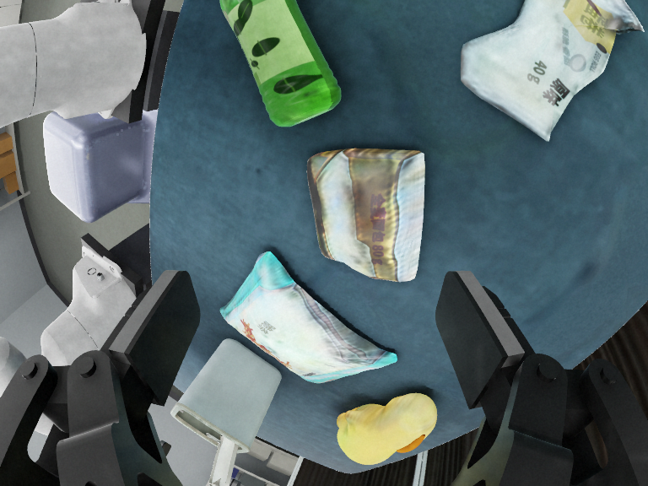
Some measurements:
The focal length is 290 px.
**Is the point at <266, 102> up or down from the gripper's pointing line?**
Go up.

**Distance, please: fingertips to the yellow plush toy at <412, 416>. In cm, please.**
Estimated at 37.7 centimeters.

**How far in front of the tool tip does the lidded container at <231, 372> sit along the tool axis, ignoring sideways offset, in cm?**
Approx. 20.9 centimeters.

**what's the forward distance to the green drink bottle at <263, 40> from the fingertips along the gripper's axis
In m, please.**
0.156 meters from the fingertips.

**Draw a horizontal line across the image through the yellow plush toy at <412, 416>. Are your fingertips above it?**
Yep.

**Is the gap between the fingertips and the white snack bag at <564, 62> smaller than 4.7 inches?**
Nope

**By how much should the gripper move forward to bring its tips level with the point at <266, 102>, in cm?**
16.6 centimeters more.

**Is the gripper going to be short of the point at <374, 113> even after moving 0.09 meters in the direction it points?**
Yep

